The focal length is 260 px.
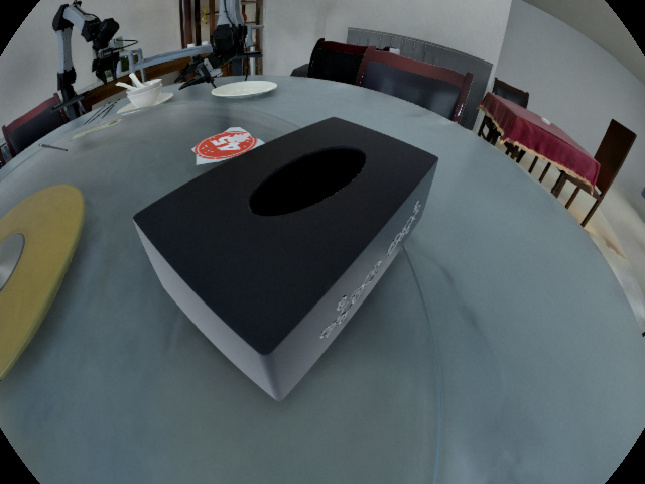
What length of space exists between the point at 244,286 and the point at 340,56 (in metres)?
1.451

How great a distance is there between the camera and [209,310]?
8.7cm

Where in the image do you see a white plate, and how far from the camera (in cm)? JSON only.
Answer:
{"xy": [234, 92], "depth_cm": 59.8}

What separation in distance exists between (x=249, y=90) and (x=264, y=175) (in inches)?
24.87

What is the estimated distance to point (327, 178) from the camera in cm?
25.8

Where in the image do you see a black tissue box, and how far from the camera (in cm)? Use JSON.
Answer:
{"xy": [249, 252], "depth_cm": 10.3}

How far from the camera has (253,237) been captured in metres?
0.109

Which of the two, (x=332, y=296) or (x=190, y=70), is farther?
(x=190, y=70)

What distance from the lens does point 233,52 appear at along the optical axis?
23.41 inches

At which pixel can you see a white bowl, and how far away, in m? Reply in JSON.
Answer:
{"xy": [139, 100], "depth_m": 0.498}

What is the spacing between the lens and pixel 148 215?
0.372 ft

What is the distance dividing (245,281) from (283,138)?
0.127 meters

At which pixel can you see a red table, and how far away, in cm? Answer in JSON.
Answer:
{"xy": [509, 123], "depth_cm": 118.0}

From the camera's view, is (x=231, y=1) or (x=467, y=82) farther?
(x=467, y=82)

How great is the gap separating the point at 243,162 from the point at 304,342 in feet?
0.373

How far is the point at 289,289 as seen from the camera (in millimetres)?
93

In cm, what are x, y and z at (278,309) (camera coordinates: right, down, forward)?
(-1.5, 2.4, 8.7)

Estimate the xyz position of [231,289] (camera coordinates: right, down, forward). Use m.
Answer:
(-0.034, 0.018, 0.090)

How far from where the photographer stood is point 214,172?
14.3 cm

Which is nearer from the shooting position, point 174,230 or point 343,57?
point 174,230

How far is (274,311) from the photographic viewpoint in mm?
87
